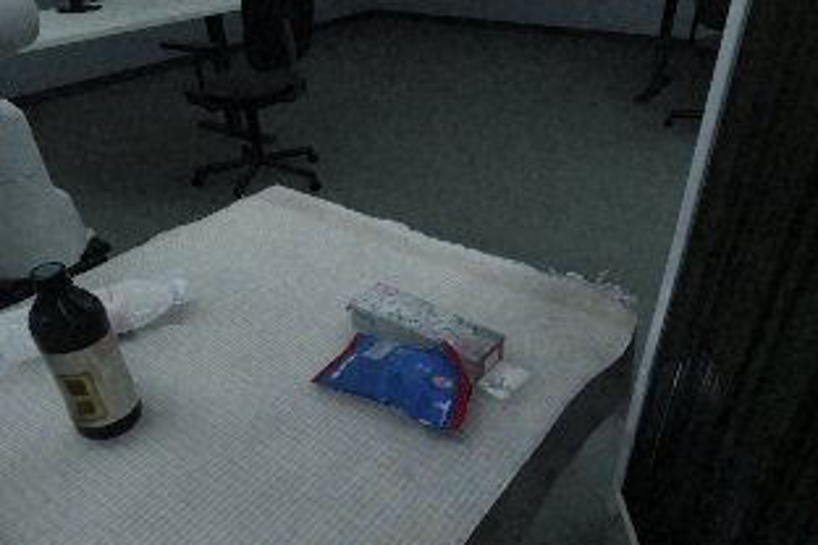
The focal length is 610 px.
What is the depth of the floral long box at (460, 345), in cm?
75.6
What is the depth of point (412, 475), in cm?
58.5
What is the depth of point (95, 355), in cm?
57.4
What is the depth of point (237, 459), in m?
0.606
